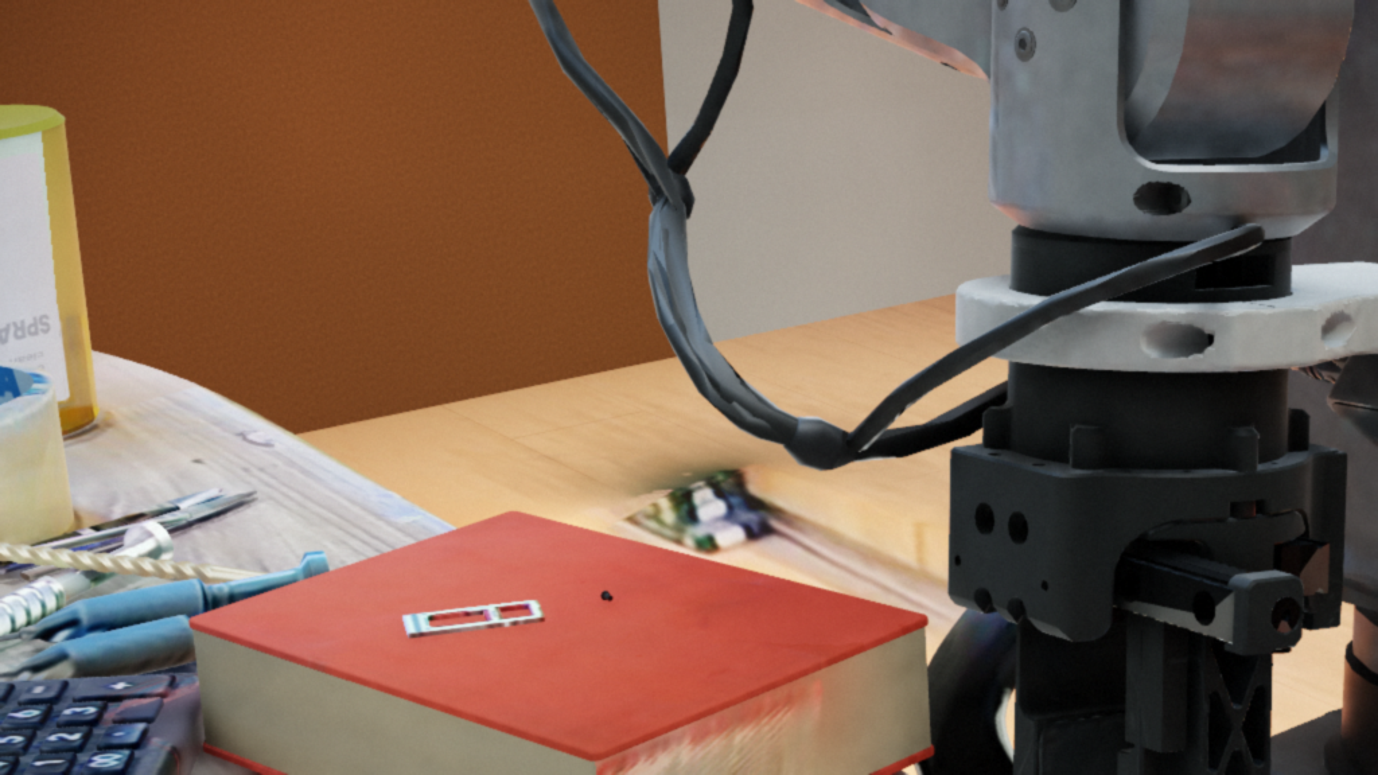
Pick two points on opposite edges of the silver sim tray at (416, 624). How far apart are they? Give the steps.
Physical span ~ 3.6 cm
Opposite edges: (405, 626), (542, 609)
Span in pixels = sqrt((542 - 405)**2 + (626 - 609)**2) = 138 px
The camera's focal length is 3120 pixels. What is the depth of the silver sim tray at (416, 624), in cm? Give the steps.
Depth = focal length * physical span / span in pixels = 3120 * 3.6 / 138 = 81.4 cm
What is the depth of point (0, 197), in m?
1.135
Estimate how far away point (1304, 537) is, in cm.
54.9
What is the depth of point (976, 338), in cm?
52.0
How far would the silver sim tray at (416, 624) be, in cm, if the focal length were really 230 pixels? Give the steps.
Depth = focal length * physical span / span in pixels = 230 * 3.6 / 138 = 6.0 cm
